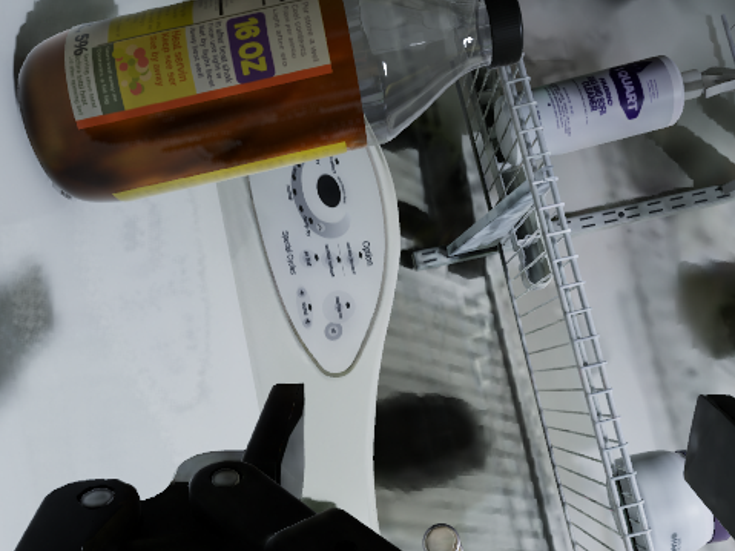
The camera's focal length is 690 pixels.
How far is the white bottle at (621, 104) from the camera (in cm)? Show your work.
Actual size ≈ 8.0 cm
Edge pixels: (612, 67), (630, 136)
Apparent size = √((630 - 612)² + (136 - 67)²) = 71 px
Depth = focal length · actual size / apparent size = 690 · 8.0 / 71 = 77.7 cm
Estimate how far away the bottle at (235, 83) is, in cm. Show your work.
Actual size ≈ 17.8 cm
Edge pixels: (26, 131), (489, 26)
Apparent size = √((489 - 26)² + (131 - 26)²) = 475 px
Depth = focal length · actual size / apparent size = 690 · 17.8 / 475 = 25.9 cm
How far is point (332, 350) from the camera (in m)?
0.638
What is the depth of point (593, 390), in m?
0.680
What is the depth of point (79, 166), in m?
0.258
